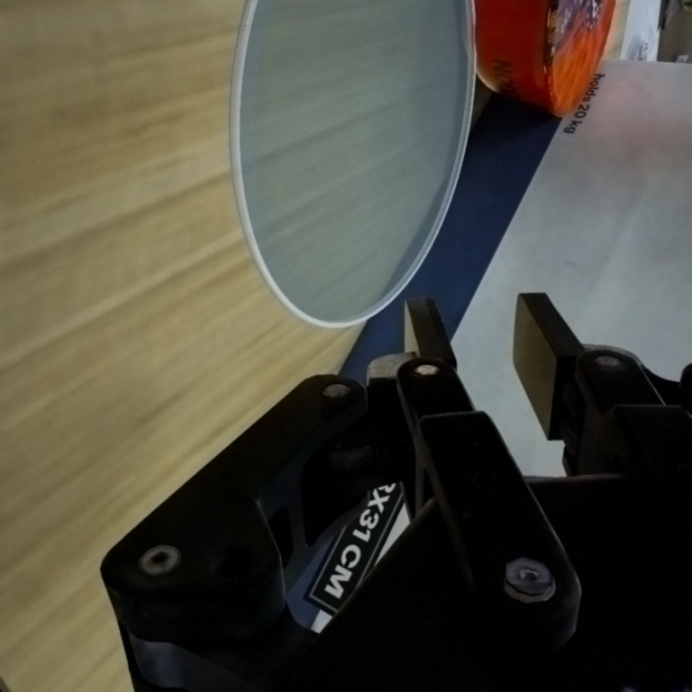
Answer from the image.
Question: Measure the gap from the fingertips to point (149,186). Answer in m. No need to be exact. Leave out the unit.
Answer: 0.16

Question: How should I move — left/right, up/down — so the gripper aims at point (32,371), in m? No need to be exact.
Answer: 0.15 left and 0.04 down

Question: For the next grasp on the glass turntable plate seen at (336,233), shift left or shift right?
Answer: left

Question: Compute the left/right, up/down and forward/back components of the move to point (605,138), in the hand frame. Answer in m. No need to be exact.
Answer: 0.15 right, 0.00 up and 0.32 forward

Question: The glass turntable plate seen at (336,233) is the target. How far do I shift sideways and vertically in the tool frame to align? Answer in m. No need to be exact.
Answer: 0.04 left and 0.03 down

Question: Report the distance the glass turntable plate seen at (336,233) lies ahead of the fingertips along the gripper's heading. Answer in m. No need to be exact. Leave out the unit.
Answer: 0.20

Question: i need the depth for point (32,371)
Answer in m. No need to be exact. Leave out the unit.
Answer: 0.24

